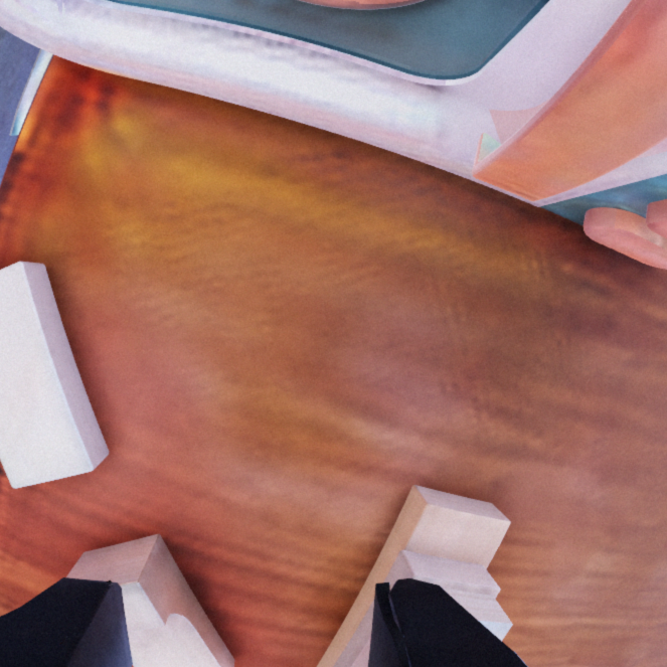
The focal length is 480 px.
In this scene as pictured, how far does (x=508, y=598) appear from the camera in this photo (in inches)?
6.05

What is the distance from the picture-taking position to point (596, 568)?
159 mm

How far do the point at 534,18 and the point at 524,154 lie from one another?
0.081ft

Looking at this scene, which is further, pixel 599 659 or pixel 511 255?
pixel 599 659

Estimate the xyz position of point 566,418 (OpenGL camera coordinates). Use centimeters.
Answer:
(8.0, -3.0, -14.8)

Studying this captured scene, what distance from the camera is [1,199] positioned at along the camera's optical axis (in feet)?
0.384

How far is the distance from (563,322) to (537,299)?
0.043 ft

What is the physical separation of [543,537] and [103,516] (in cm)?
15.1

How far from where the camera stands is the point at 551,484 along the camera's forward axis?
0.150 meters

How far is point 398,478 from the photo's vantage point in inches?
5.58

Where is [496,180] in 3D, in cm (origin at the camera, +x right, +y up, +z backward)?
(3.8, 3.4, -10.0)

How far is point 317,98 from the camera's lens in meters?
0.104

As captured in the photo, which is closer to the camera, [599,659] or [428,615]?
[428,615]

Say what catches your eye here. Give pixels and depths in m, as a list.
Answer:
- rectangular block (38,411): 0.111 m

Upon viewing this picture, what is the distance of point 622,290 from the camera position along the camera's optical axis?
14.7 cm

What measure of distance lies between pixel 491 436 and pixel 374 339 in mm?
50

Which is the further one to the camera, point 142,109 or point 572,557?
point 572,557

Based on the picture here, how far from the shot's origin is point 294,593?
0.142 metres
